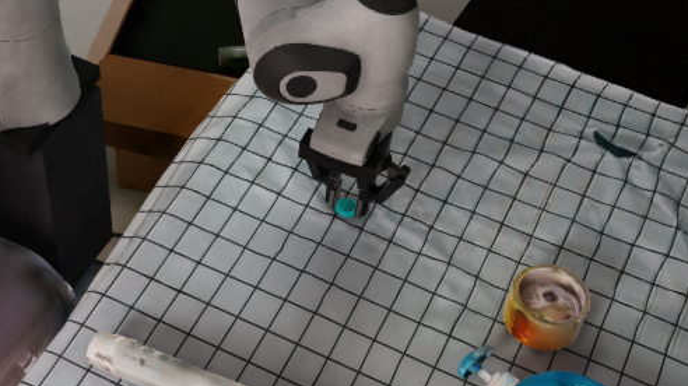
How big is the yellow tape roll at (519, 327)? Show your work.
True size ≈ 10.0 cm
Opposite edges: (531, 347), (562, 267)
Size in the image = √((562 − 531)² + (347 − 267)²) = 86 px
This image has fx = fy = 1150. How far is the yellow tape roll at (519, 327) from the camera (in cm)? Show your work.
Depth = focal length × true size / size in the image = 1150 × 10.0 / 86 = 133.7 cm
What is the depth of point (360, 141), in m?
1.238
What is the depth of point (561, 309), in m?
1.319
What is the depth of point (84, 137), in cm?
159.3
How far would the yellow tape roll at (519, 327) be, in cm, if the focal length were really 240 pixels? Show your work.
Depth = focal length × true size / size in the image = 240 × 10.0 / 86 = 27.9 cm
